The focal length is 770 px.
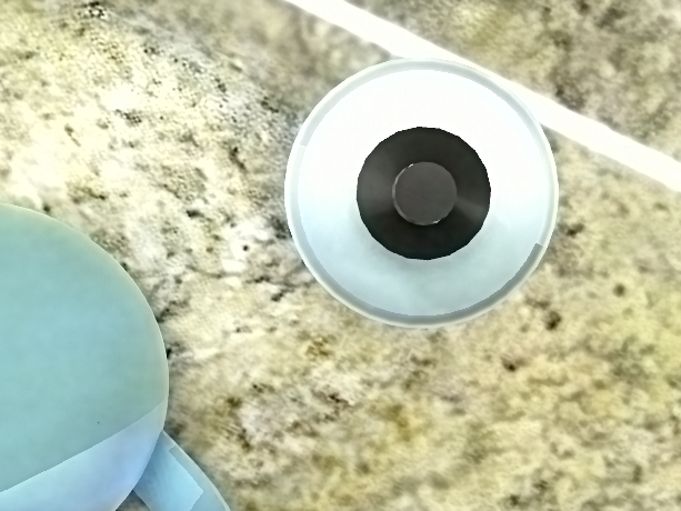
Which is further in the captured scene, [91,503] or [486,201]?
[91,503]

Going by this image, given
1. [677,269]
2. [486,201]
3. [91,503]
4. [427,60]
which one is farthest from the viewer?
[677,269]

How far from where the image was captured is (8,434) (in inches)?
7.55

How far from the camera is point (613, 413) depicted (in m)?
0.294

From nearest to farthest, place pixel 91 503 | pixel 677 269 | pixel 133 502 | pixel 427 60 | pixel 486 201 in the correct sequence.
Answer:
pixel 486 201, pixel 427 60, pixel 91 503, pixel 677 269, pixel 133 502

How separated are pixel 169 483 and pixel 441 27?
19.4 cm

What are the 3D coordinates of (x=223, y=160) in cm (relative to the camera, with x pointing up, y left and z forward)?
(3.6, 4.4, 30.0)

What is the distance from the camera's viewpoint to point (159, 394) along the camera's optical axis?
27.4 cm

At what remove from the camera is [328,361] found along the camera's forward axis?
30.3 centimetres

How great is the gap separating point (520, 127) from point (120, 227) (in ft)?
0.608

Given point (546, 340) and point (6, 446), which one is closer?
point (6, 446)

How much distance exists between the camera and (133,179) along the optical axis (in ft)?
0.997

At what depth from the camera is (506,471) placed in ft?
0.983

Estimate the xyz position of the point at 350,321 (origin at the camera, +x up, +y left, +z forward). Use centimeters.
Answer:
(-2.6, -0.4, 30.1)

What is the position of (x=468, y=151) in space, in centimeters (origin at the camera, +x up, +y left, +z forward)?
(2.0, -2.4, 14.6)

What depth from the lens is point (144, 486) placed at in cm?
28.1

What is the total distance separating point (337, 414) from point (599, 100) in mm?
158

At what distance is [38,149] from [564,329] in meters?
0.215

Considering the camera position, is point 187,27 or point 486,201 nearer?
point 486,201

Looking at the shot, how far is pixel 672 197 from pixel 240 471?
0.200 meters

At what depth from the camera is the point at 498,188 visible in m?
0.167

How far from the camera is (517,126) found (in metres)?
0.170

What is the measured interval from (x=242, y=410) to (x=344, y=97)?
170 millimetres
